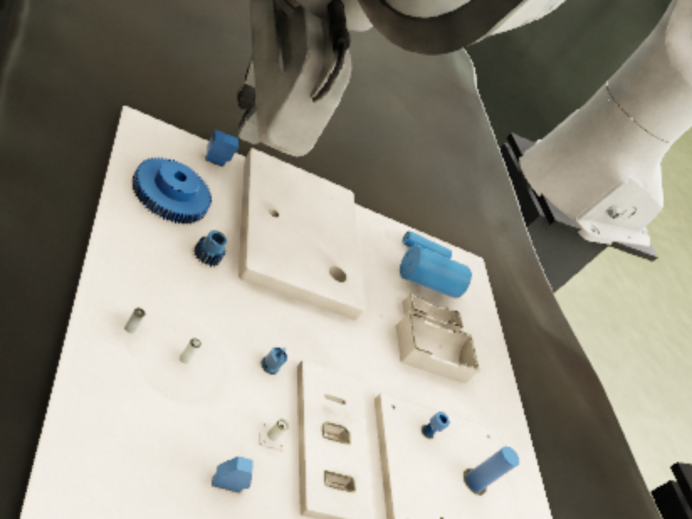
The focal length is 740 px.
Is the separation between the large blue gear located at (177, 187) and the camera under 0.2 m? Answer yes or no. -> no
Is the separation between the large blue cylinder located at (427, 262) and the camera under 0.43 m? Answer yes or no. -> no
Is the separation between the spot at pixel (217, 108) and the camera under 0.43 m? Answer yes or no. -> no
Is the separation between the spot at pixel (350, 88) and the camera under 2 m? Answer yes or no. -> yes
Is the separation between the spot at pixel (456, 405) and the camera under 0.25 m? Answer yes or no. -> no
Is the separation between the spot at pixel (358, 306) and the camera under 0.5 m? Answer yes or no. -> no
